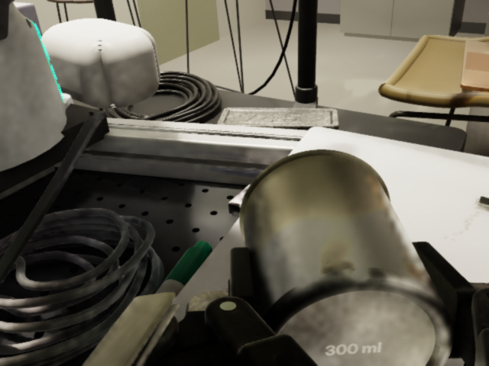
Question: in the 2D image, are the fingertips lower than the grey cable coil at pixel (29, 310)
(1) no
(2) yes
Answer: (1) no

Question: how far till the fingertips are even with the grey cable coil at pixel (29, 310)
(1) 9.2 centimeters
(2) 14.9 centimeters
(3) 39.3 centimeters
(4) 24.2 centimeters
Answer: (1) 9.2 centimeters

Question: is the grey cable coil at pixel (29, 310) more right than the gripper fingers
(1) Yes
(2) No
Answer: (2) No

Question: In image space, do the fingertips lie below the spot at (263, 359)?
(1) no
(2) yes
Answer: (1) no

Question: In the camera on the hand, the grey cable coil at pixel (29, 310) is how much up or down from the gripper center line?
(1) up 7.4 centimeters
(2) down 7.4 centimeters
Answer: (2) down 7.4 centimeters

